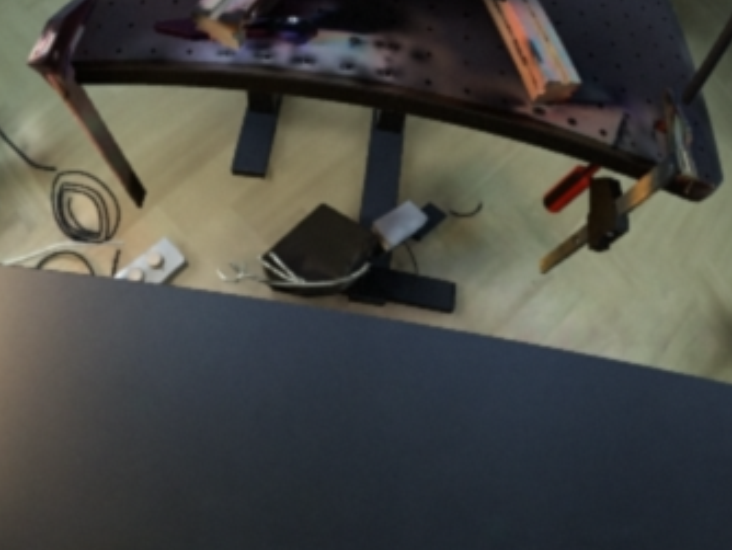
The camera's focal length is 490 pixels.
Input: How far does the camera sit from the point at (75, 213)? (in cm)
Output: Looks like 103.9cm.
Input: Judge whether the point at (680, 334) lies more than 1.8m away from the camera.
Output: no
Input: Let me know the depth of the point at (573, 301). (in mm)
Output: 1145mm from the camera.
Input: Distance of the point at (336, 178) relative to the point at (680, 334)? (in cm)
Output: 100.4cm or so.
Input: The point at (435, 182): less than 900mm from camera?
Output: no
